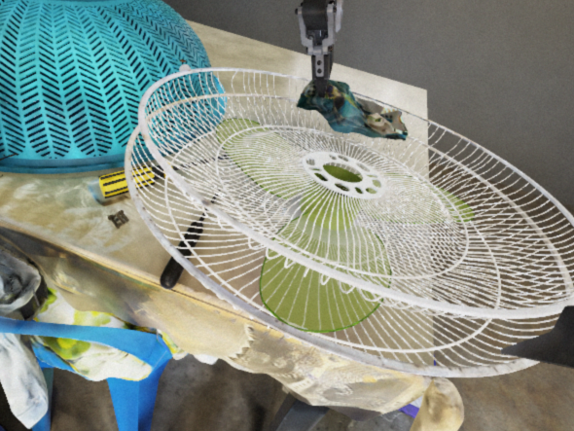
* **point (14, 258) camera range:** 0.320m
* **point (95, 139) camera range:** 0.369m
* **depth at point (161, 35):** 0.421m
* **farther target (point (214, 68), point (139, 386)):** Point (139, 386)
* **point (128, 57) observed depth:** 0.380m
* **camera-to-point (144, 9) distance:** 0.428m
